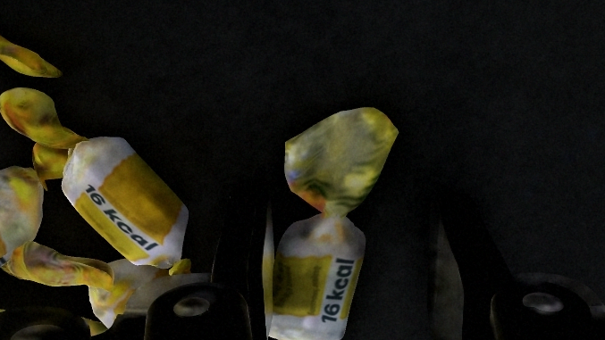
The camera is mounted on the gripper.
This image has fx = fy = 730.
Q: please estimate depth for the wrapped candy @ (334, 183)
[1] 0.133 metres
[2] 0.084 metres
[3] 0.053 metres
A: [1] 0.133 metres
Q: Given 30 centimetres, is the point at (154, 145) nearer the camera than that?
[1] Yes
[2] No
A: [1] Yes
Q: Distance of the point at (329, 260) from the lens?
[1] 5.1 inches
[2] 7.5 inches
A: [1] 5.1 inches
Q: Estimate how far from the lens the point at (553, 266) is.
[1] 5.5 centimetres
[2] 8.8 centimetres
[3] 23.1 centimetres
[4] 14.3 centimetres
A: [4] 14.3 centimetres
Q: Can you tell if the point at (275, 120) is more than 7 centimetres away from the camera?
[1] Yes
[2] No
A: [1] Yes
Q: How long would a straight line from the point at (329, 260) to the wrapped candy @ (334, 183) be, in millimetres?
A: 14 millimetres
